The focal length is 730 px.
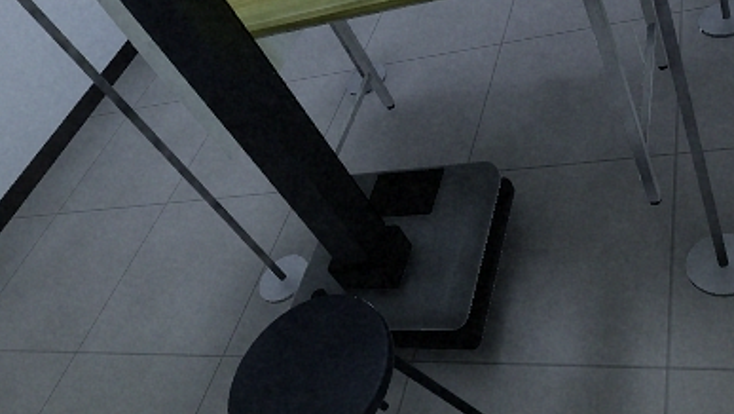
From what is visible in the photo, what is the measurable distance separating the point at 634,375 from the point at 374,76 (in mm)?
1310

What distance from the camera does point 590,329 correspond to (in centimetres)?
160.3

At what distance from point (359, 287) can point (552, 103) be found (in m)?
0.860

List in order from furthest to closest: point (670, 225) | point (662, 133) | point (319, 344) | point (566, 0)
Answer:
point (566, 0) > point (662, 133) > point (670, 225) > point (319, 344)

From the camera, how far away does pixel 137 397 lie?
215.8cm

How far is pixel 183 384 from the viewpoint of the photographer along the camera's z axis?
210.6 cm

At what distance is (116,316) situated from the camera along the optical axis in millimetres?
2451

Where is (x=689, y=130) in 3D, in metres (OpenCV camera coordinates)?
(0.580, -0.137, 1.252)

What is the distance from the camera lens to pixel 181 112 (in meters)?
3.177

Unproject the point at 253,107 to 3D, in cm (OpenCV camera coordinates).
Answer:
(-20.5, -18.2, 134.7)

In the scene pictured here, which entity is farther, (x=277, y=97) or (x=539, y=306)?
(x=539, y=306)

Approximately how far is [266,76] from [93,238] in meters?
1.699

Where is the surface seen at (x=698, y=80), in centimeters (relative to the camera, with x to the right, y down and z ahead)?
(91.8, -34.8, 191.6)

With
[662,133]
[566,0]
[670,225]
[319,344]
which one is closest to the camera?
[319,344]

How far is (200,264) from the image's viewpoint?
2423 mm

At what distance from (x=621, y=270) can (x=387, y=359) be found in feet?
2.320

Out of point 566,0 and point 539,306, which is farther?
point 566,0

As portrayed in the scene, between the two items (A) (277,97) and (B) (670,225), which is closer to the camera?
(A) (277,97)

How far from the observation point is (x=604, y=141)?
6.364ft

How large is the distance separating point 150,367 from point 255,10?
1.111 meters

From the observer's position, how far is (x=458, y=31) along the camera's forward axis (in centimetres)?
262.3

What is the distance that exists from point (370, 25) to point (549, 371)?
178.2 cm

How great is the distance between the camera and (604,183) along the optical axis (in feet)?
6.061
